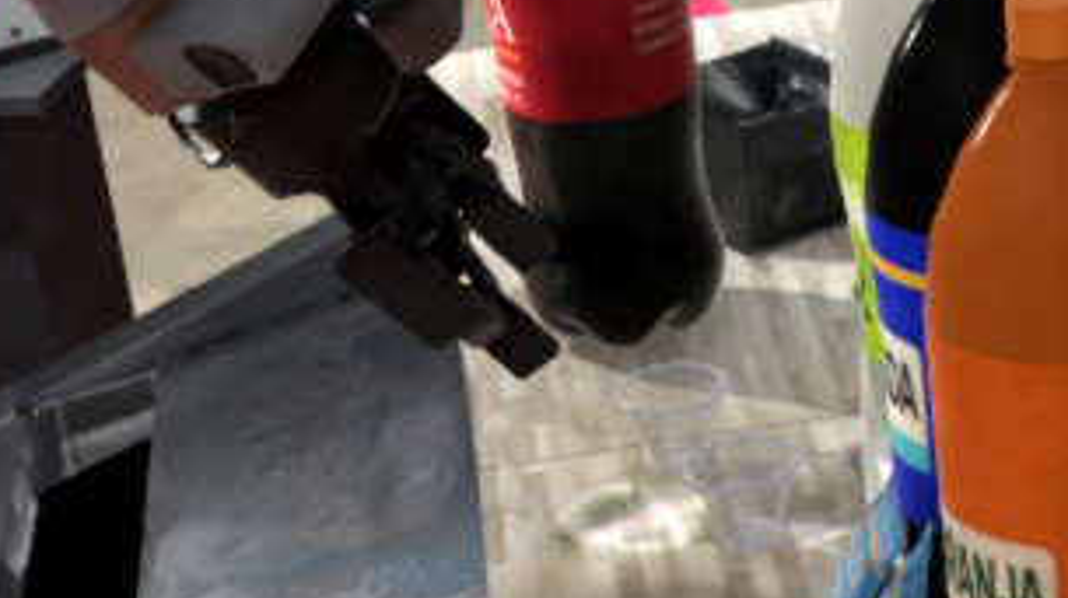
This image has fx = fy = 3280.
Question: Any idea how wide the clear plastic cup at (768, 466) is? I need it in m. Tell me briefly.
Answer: About 0.05 m across.

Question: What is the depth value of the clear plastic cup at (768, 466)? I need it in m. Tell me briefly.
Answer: Somewhere near 1.47 m.

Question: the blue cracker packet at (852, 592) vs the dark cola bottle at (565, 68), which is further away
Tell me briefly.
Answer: The dark cola bottle is more distant.

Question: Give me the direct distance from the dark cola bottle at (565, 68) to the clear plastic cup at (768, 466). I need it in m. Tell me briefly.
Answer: It's about 0.24 m.

